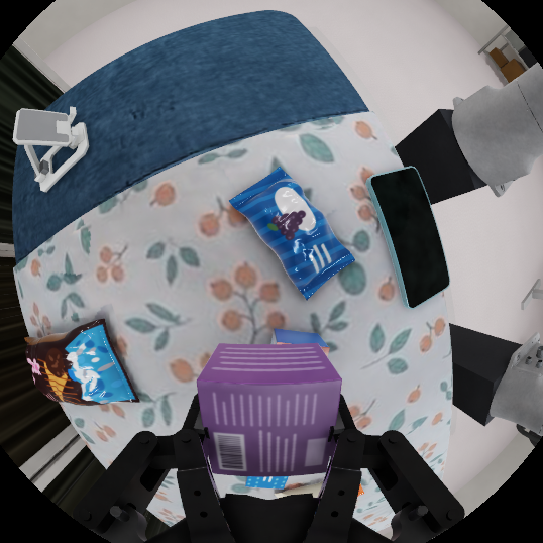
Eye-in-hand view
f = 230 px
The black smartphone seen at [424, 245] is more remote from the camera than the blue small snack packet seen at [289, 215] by 3.1 cm.
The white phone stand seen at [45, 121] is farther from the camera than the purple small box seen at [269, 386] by 5.1 cm.
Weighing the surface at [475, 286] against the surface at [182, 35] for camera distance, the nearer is the surface at [182, 35].
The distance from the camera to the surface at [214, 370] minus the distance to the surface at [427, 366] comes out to -13.9 cm.
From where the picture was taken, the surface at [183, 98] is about 20.6 cm away.
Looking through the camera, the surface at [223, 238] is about 21.6 cm away.
